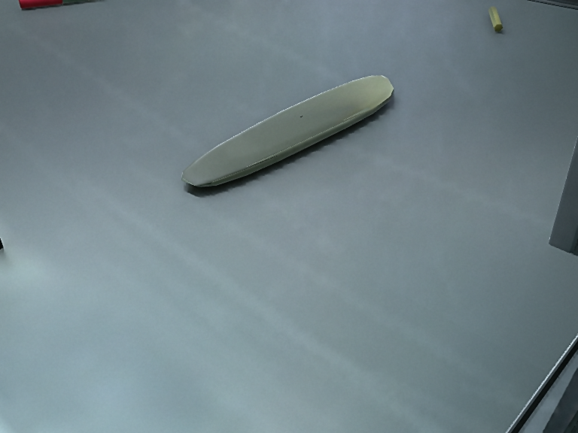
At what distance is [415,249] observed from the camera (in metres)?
0.26

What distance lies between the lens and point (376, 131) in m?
0.35

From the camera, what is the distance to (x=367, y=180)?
0.31 metres

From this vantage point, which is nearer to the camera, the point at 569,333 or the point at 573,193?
the point at 569,333

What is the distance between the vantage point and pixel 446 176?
1.020ft

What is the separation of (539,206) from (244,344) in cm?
15.5

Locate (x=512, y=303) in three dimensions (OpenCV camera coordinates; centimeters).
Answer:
(8.4, 3.3, 23.6)

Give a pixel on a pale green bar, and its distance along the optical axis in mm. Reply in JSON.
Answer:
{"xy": [330, 106], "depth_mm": 358}

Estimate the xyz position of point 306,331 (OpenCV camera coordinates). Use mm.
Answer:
(6, 42, 226)

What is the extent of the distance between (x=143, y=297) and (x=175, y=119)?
6.06 inches

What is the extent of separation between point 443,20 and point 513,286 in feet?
1.06

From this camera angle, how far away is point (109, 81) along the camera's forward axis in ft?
1.37

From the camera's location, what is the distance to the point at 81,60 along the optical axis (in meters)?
0.45

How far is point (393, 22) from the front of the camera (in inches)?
19.85

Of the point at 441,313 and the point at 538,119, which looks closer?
the point at 441,313

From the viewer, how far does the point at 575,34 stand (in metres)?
0.47

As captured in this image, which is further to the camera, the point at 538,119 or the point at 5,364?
the point at 538,119

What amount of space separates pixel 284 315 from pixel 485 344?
2.83 inches
